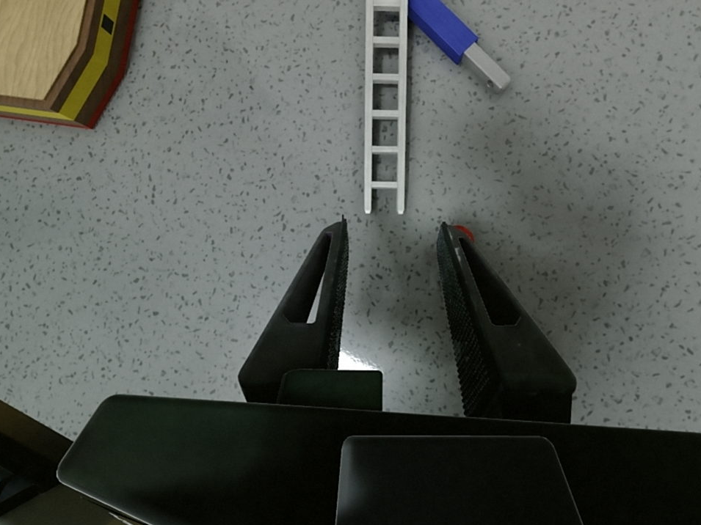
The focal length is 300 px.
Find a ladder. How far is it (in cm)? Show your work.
Location: (400, 203)
Edge pixels: (364, 107), (405, 107)
Size in pixels = 405 - 364 = 41 px
Real size: about 2.2 cm
Distance = focal length * real size / size in pixels = 300 * 2.2 / 41 = 16.1 cm
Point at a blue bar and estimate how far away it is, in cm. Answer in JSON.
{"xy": [433, 27], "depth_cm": 16.4}
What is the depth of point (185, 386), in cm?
17.7
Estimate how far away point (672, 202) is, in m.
0.16
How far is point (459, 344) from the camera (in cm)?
9.0
